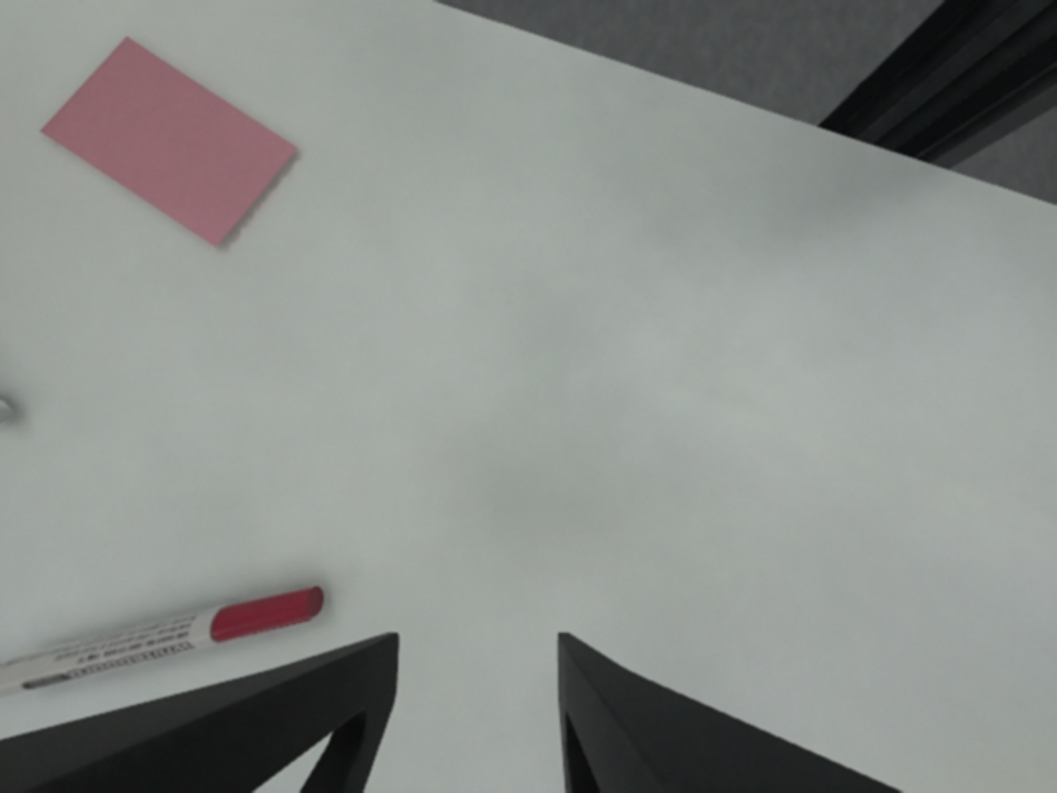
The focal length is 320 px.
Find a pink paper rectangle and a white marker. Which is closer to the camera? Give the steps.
Pink paper rectangle: at (169, 113), depth ≈ 18.5 cm
White marker: at (154, 636), depth ≈ 15.0 cm
Depths: 15.0 < 18.5
Closer: white marker
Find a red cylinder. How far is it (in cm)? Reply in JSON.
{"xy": [232, 615], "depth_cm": 15.3}
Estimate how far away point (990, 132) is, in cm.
26.4
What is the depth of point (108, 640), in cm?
15.1
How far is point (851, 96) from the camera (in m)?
0.298
